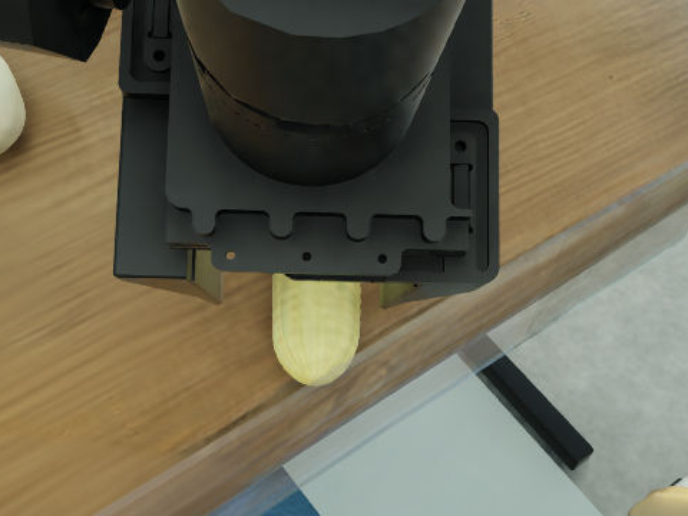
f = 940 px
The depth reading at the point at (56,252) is 14 inches.
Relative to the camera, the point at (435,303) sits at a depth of 14 inches.
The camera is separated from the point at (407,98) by 8 inches.
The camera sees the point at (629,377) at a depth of 44 inches.
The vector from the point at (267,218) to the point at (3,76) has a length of 7 inches.
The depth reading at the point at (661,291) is 48 inches.
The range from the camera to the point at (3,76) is 15 inches.
